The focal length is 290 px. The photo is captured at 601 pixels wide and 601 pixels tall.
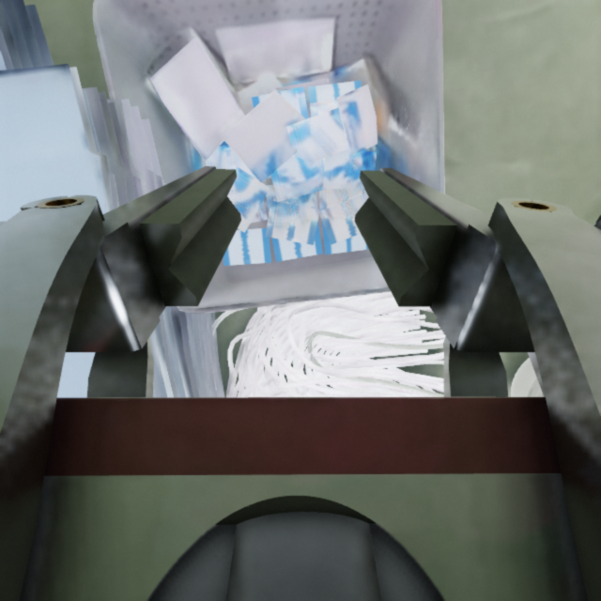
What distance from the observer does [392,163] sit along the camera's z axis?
0.160 metres

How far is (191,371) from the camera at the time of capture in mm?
144

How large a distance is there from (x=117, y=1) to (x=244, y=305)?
0.130m

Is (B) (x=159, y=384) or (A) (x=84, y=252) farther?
(B) (x=159, y=384)

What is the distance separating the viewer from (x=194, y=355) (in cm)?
16.8

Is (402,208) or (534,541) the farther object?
(402,208)

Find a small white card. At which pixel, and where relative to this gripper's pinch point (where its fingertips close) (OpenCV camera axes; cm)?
[188,69], offset (-5.4, -7.1, 2.7)

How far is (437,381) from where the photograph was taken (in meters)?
0.197

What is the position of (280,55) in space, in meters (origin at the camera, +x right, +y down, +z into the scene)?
(-0.010, -0.126, 0.148)

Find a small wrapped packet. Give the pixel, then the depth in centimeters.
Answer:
(346, 165), 16.8 centimeters

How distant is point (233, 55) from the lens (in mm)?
145

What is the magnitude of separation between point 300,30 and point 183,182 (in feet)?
0.376

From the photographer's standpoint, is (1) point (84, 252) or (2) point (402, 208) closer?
(1) point (84, 252)

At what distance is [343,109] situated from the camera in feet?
0.524

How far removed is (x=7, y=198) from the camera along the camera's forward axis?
0.096 m

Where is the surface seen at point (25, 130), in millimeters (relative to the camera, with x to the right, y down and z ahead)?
(-91, -56, 94)

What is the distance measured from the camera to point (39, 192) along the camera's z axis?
3.78 inches

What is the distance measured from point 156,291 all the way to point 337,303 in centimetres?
13.4

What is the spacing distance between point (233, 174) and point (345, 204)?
0.093m
